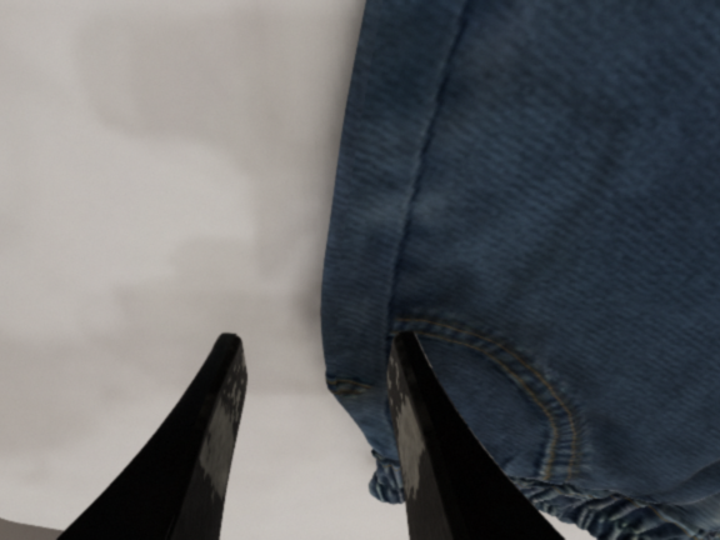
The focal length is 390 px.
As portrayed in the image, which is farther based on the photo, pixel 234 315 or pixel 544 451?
pixel 544 451

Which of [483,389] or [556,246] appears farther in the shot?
[483,389]

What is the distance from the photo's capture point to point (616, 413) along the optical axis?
15.0 centimetres

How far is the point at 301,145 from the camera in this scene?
4.17 inches

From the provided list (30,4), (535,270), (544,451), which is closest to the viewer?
(30,4)

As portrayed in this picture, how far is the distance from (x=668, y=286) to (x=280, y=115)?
12.0cm

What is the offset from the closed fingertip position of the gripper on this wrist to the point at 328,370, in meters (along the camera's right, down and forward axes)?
(0.001, 0.012, 0.028)

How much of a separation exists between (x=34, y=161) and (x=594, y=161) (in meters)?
0.149

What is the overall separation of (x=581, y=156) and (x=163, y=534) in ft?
0.375

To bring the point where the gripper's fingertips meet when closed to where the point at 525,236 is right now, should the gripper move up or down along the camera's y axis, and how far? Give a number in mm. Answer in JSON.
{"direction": "up", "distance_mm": 35}

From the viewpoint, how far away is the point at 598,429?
0.161 meters

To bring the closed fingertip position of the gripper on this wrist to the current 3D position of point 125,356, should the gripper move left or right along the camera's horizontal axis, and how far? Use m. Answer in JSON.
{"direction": "left", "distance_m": 0.088}

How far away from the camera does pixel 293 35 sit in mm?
89

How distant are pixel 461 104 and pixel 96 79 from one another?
89mm

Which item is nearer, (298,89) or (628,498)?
(298,89)

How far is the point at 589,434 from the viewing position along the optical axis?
0.161 m

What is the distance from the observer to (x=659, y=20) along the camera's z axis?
0.266ft

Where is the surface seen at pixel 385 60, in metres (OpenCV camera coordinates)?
(0.005, -0.045, 0.084)

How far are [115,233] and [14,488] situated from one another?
0.811 ft

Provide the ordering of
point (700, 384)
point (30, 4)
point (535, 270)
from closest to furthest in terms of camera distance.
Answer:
point (30, 4), point (535, 270), point (700, 384)

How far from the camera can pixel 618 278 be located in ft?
0.390

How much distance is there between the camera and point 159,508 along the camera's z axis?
0.064 meters

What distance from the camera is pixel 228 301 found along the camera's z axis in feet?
0.463

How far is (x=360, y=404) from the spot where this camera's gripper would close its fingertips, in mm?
55

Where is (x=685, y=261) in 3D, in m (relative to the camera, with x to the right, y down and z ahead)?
(0.088, -0.002, 0.116)

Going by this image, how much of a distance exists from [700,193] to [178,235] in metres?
0.144

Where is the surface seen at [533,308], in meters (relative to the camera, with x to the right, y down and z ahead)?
(0.052, 0.012, 0.126)
